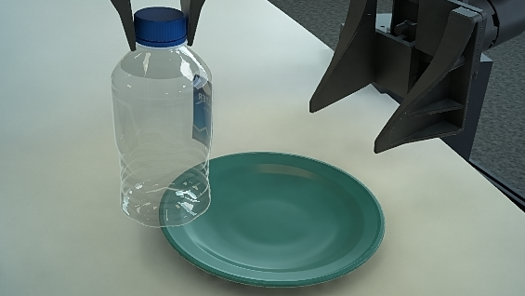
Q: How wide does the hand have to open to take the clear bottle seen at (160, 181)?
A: Around 5.9 cm.
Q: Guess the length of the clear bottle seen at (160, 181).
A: Around 11.4 cm.
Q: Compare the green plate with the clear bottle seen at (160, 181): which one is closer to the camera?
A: The clear bottle.
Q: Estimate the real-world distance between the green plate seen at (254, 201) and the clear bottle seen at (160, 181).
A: Around 13.7 cm.
